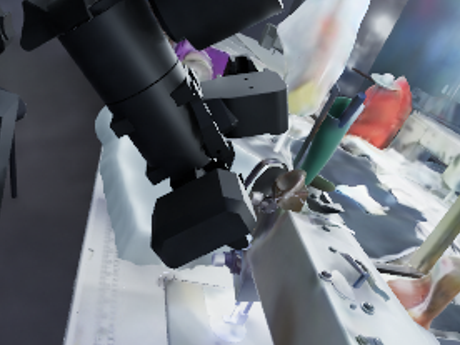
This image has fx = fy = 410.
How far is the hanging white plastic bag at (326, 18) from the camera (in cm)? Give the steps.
Real size ≈ 15.6 cm
Edges: (298, 7), (358, 31)
Apparent size = √((358 − 298)² + (31 − 7)²) = 65 px
Depth = focal length × real size ÷ apparent size = 410 × 15.6 ÷ 65 = 98.4 cm
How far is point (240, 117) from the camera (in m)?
0.272
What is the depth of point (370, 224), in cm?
111.3
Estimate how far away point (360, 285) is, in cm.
33.3
